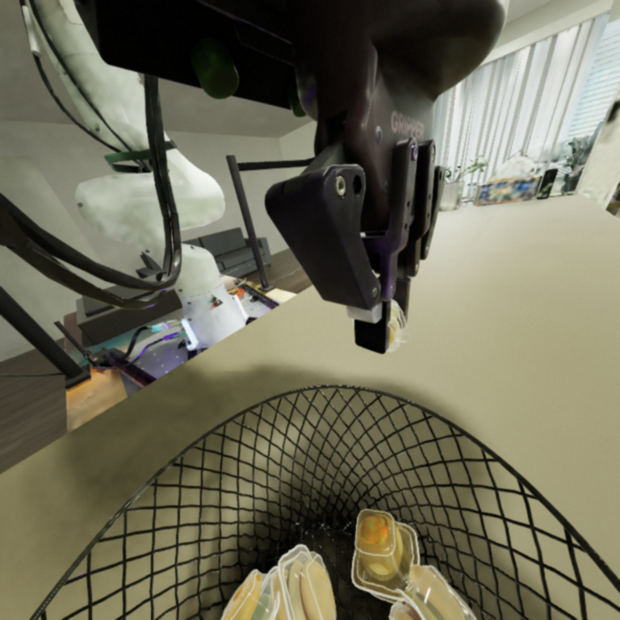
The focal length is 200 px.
How far does the patterned box located at (510, 194) lie from the point of view of this shot, in cm? 113.5 cm
How far does the black basket located at (97, 539) lie from the point of view of this shot, in cm? 8.6 cm
How far does the packaged food located at (400, 327) lie from the point of view of this shot, in cm? 12.9 cm
